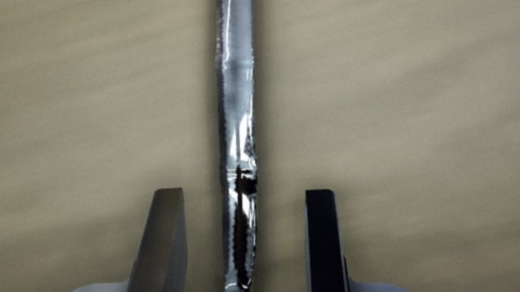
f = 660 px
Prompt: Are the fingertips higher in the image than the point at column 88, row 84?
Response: No.

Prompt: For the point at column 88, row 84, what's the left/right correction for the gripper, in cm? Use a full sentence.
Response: The arm's lateral step to align the jaws with the point at column 88, row 84 is 4.1 centimeters left.

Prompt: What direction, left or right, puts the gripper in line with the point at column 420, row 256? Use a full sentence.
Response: In this image, the point at column 420, row 256 sits on the gripper's right.

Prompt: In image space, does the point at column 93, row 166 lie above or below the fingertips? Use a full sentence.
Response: The point at column 93, row 166 appears above the fingertips in the image.

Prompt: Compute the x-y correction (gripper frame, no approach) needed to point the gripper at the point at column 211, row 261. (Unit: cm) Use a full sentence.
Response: Getting the TCP in line with the point at column 211, row 261 takes 0.9 centimeters left and 2.1 centimeters down.

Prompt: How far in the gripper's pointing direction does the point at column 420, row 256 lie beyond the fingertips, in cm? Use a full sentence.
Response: Looking down the gripper's axis, the fingertips are behind the point at column 420, row 256 by 1.3 centimeters.

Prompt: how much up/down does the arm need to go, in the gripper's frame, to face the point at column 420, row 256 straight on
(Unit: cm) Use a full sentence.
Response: In the gripper frame, the vertical correction needed to align with the point at column 420, row 256 is 2.0 centimeters down.

